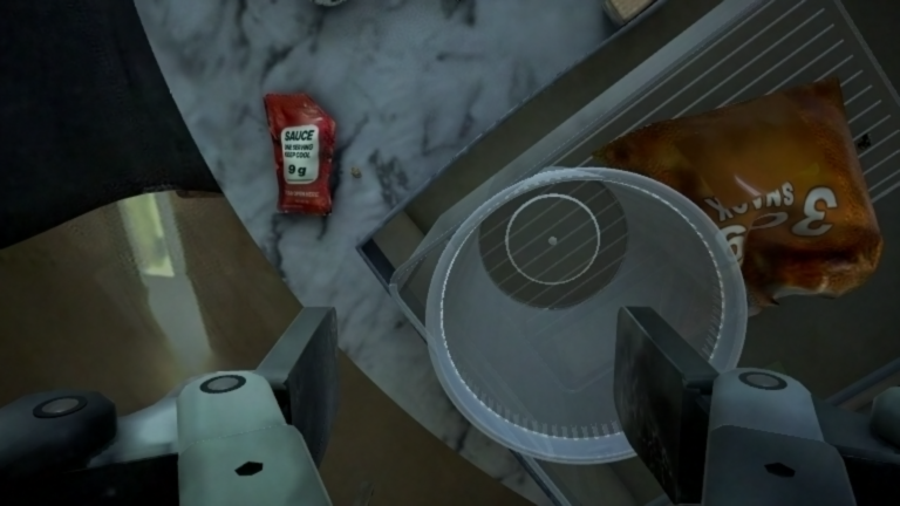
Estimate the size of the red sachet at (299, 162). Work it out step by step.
Actual span: about 6.9 cm
Edges: (299, 93), (299, 212)
Span in the image = 212 - 93 = 119 px
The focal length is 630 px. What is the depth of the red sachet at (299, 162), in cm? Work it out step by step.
Depth = focal length * actual span / span in the image = 630 * 6.9 / 119 = 36.5 cm
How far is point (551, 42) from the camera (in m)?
0.34
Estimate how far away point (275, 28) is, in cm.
35.3
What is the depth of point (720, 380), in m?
0.09
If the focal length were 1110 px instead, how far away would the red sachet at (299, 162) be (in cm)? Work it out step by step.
Depth = focal length * actual span / span in the image = 1110 * 6.9 / 119 = 64.4 cm
